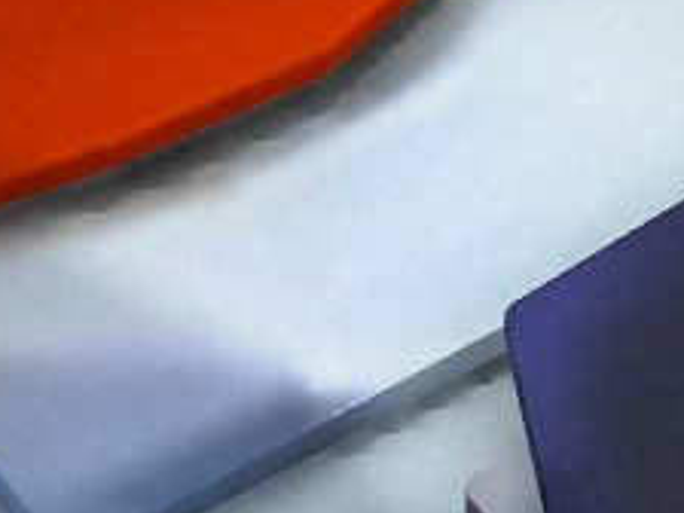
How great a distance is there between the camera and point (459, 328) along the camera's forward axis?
0.542 metres

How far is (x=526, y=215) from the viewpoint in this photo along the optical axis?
54.9cm

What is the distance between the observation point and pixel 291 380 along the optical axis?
1.764 feet

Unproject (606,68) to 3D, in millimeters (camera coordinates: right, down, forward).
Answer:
(20, -14, 559)

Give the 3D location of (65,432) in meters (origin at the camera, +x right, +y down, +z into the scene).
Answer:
(-0.020, 0.013, 0.533)

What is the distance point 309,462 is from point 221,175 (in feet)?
0.083

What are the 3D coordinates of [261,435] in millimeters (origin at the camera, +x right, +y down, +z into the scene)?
(-6, 13, 534)

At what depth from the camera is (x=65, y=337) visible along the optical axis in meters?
0.539

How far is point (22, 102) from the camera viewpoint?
549 mm

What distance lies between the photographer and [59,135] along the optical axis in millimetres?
545

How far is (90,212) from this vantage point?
54.7 centimetres

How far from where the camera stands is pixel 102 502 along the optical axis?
529 millimetres

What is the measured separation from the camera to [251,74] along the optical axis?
1.803 feet

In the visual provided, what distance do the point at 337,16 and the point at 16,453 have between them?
0.046 m
